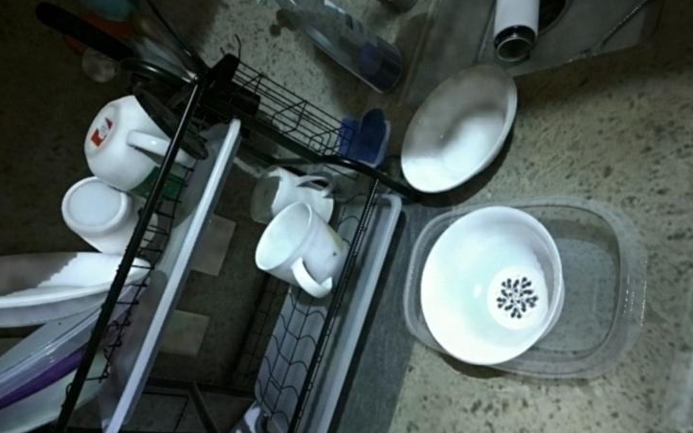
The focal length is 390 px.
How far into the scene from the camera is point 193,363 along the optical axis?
67.6cm

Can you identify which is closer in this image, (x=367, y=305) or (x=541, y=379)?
(x=541, y=379)

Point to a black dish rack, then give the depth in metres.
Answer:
[217,95], 0.480 metres

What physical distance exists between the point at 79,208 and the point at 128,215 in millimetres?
53

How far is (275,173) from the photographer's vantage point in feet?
2.015

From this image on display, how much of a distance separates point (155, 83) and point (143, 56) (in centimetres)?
5.2

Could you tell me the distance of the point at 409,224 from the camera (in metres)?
0.569

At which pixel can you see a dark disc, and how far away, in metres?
[145,94], 0.432 metres

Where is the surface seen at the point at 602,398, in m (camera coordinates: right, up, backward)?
(0.208, -0.148, -0.316)

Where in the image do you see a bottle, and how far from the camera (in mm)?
(315,15), 647 mm

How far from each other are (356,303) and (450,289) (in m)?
0.171

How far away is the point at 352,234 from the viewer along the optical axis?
2.072 ft

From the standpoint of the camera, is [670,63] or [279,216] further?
[279,216]

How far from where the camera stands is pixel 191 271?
2.177 feet

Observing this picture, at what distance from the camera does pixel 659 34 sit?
0.383m

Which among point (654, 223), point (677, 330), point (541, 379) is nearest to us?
point (677, 330)

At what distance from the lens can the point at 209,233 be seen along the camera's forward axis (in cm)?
67.3

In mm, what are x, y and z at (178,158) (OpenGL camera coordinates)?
(-186, 64, -435)

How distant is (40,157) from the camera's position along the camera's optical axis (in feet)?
1.794

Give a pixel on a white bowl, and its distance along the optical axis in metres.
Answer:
[514, 258], 0.410 metres

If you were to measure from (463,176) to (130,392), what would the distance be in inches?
17.13

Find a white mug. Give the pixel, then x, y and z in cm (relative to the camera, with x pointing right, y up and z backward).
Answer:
(300,248), at (-5.8, -4.0, -48.7)
